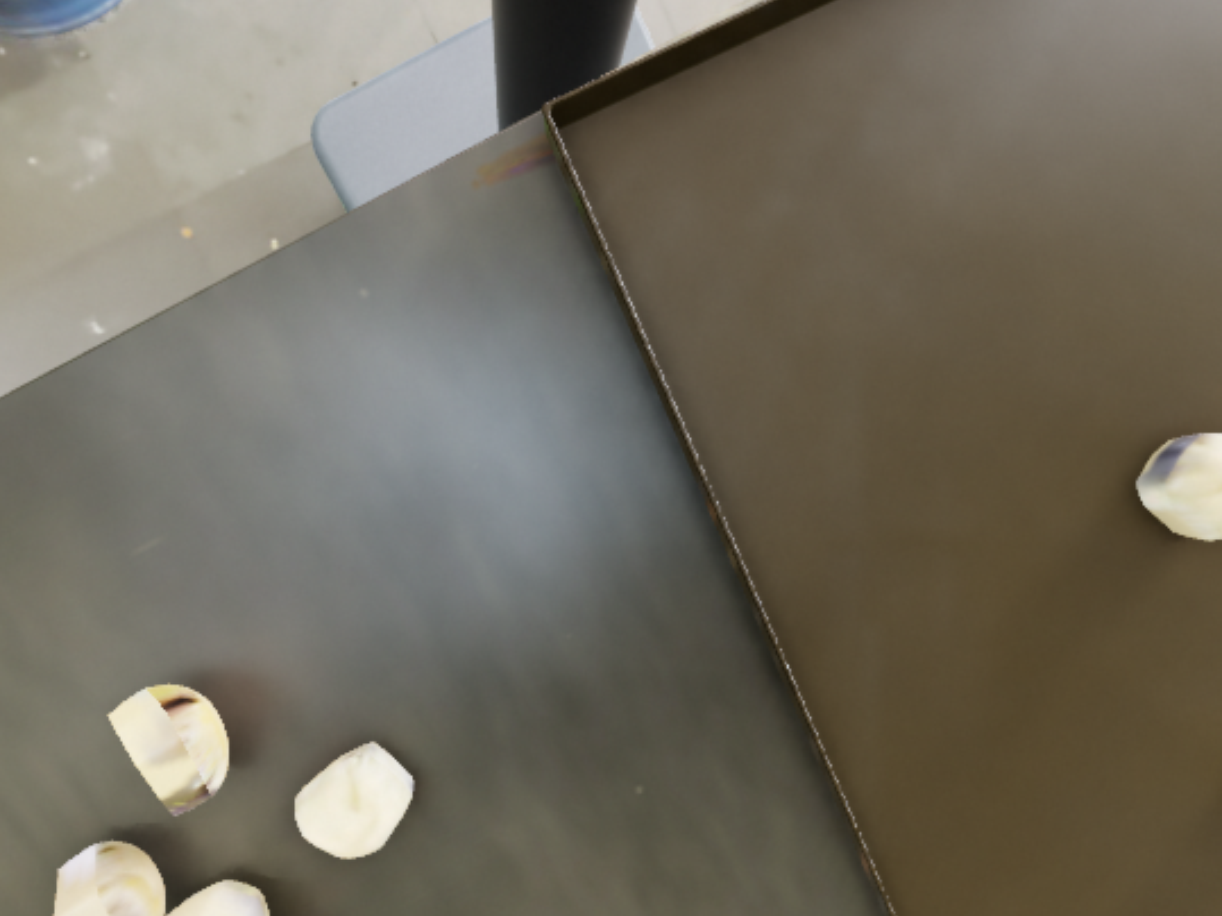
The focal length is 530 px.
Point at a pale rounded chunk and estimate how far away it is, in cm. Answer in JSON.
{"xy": [334, 810], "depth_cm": 19.1}
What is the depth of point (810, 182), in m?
0.198
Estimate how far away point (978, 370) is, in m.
0.211
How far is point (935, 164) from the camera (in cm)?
20.1
